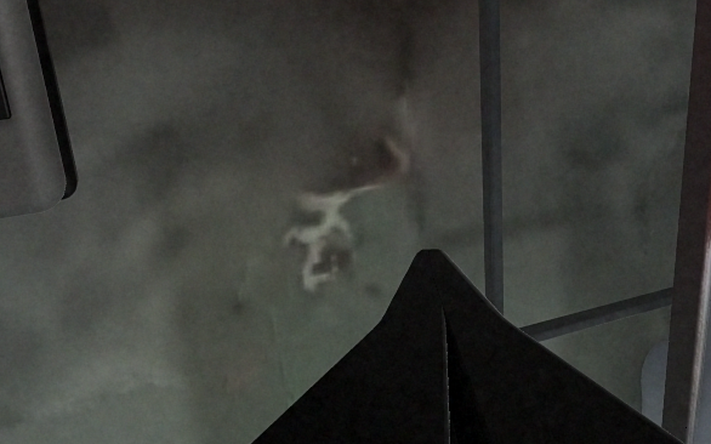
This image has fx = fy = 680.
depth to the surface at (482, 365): 6.7 cm
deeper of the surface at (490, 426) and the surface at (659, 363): the surface at (659, 363)
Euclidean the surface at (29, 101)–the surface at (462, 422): 93.0 cm
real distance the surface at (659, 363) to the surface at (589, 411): 172.9 cm
